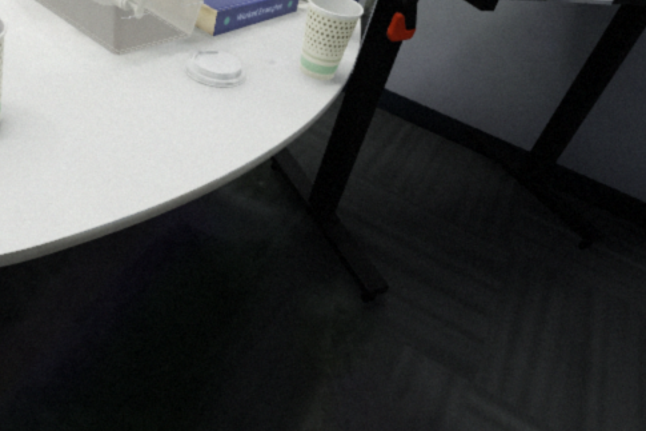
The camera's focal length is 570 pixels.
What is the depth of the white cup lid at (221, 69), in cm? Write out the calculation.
Actual span ≈ 9.2 cm
Endpoints: (185, 62), (246, 74)
Span in pixels = √((246 − 185)² + (74 − 62)²) = 62 px
Distance = focal length × actual span / span in pixels = 570 × 9.2 / 62 = 84.6 cm
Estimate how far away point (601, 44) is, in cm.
177.0
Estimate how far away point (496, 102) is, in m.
2.171
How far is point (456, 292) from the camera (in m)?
1.644
